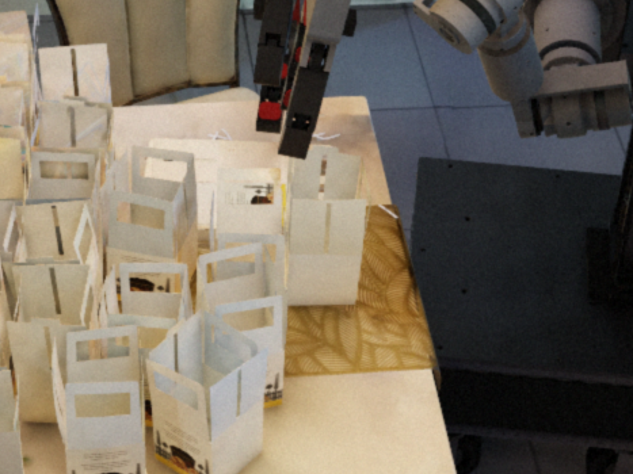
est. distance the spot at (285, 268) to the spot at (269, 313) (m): 0.1
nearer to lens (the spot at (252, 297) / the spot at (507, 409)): spot at (252, 297)
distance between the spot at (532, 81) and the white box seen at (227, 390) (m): 0.6
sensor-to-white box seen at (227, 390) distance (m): 2.3
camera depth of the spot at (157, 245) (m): 2.6
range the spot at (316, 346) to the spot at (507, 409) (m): 0.6
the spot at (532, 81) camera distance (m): 2.4
